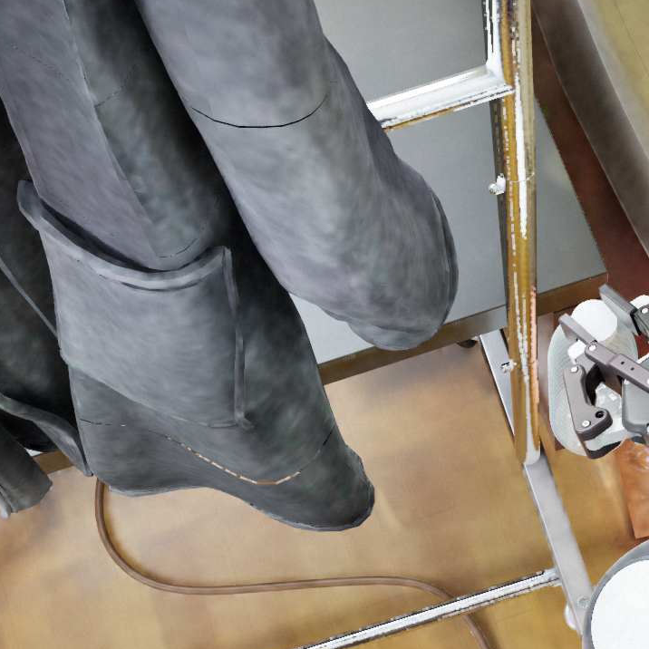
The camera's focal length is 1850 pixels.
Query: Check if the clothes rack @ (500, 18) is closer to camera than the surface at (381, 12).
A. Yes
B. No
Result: A
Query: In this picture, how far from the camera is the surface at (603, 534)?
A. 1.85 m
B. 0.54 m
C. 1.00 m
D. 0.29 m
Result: A
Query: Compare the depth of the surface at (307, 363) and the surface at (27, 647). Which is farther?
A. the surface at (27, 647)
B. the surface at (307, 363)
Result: A
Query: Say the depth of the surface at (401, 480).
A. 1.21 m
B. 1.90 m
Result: B
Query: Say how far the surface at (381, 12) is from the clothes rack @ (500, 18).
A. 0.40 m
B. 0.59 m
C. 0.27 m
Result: B
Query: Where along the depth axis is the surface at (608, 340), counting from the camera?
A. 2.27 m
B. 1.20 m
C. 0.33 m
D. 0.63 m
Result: B
